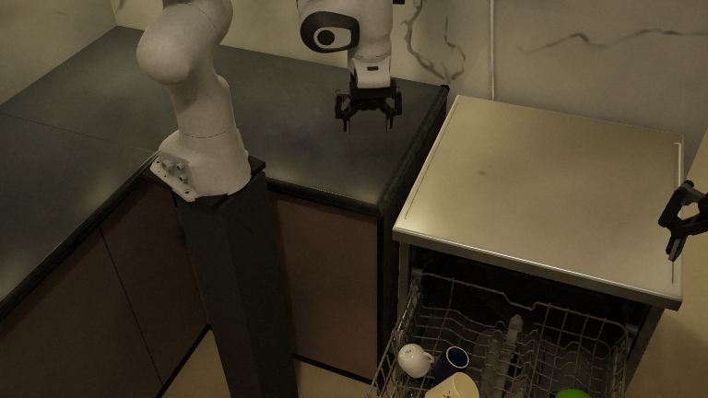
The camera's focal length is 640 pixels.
From where the picture was taken, the white cup at 412,364 is about 1.5 meters away.
In this image, the depth of the dishwasher rack at 491,380 is roughly 1.5 meters.
In camera coordinates, the point at 443,182 has a depth of 1.5 meters.
The distance between the lens and the point at 440,376 is 1.5 meters.
The z-distance from the camera to the point at 166,151 is 1.3 meters.
Measured from the camera, the point at 107,91 is 1.9 meters away.
